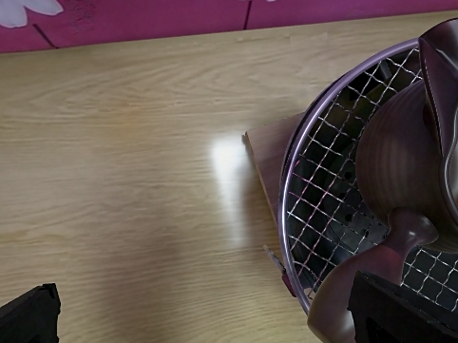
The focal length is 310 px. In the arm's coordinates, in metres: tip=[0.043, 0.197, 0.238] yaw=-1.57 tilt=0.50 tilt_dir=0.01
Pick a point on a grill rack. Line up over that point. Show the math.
Grill rack: at (295, 278)
Where the gripper would land: (204, 220)
Offset right in the image ≈ 0.062 m
Offset up in the image ≈ -0.029 m
Image right, in the arm's axes = (cos(yaw), sin(yaw)) = (cos(-1.57), sin(-1.57)) = (0.001, -1.000)
Image up, in the arm's axes = (-sin(yaw), cos(yaw)) = (1.000, 0.001)
Move = offset right × image right + offset up × image up = 0.062 × (0.001, -1.000) + (-0.029) × (1.000, 0.001) = (-0.029, -0.062) m
New position = tip + move = (0.043, 0.197) + (-0.029, -0.062) = (0.014, 0.135) m
Distance to move = √((-0.029)² + (-0.062)²) = 0.068 m
Lined up before the move (within 0.02 m)? 0.068 ≥ 0.02, so no
